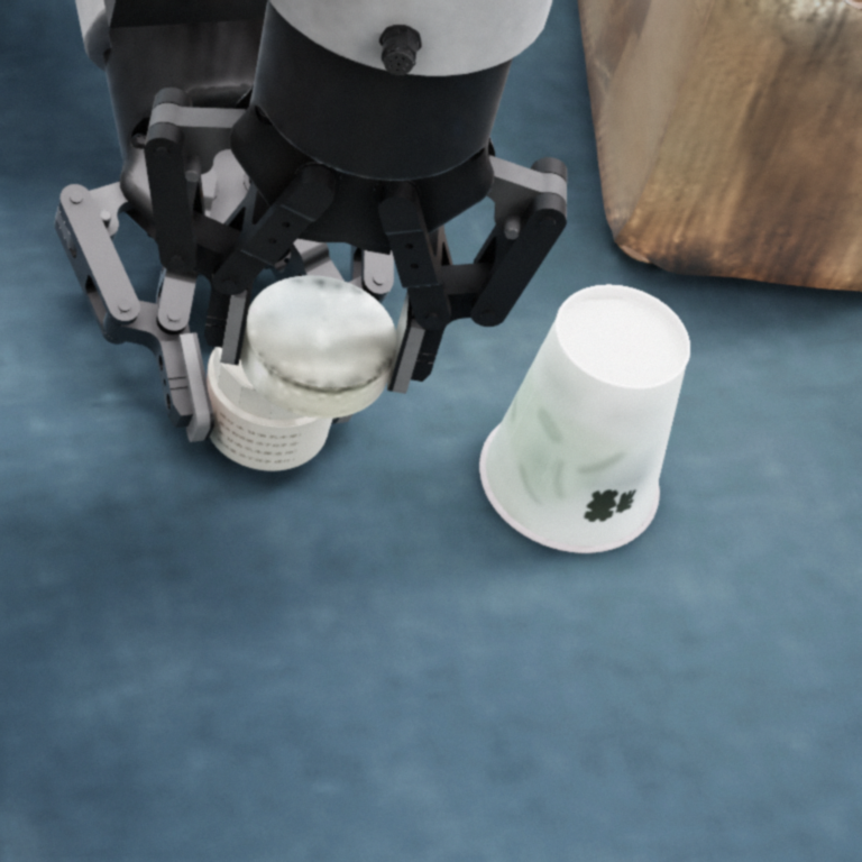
[request] The white cup near (603, 457) — how wide is it in reality, in mm? Format: JSON
[reply] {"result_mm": 61}
[request] How much does the white cup near (603, 457) measure along its longest side, in mm? Format: JSON
[reply] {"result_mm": 105}
[request] Work out how far the white cup near (603, 457) is from the camera's viewpoint. Measure in mm. Format: JSON
[reply] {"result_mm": 739}
